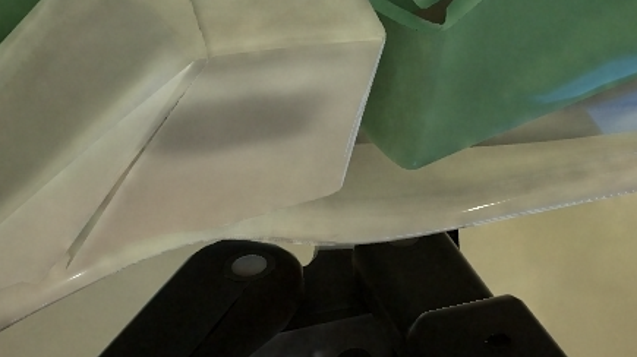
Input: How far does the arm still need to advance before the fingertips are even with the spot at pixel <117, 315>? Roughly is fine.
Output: 6 cm from the fingertips.
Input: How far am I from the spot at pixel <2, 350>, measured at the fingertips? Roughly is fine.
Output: Estimated at 15 cm.
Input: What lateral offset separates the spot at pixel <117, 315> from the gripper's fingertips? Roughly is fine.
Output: Roughly 10 cm left.
